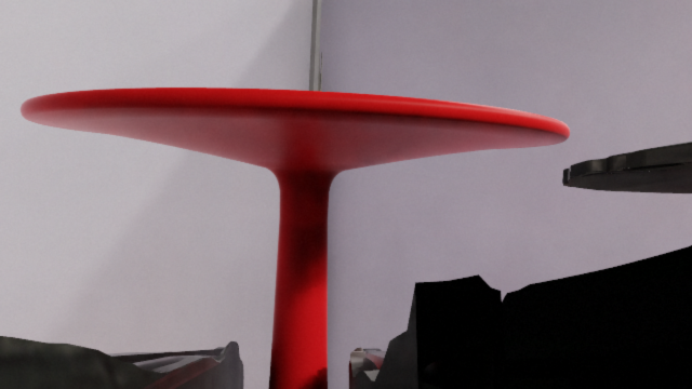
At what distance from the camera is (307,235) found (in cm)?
7.9

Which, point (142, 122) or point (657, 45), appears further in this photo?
point (657, 45)

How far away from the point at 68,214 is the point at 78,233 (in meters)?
0.03

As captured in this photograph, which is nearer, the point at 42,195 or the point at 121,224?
the point at 42,195

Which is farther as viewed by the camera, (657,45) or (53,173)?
(657,45)

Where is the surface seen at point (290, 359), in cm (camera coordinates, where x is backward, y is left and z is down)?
(-7.9, 0.8, 2.5)

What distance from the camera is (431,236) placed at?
0.77 m

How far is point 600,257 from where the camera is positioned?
633 millimetres

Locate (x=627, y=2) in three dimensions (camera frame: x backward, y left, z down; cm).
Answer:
(-61.4, -33.1, -22.6)

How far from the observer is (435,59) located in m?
0.76

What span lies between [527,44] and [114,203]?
55.3 cm

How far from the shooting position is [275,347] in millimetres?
81

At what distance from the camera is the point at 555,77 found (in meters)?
0.66

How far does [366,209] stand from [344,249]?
0.08 m

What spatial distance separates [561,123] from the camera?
60mm

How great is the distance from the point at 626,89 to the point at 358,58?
396 millimetres

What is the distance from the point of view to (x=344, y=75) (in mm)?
859
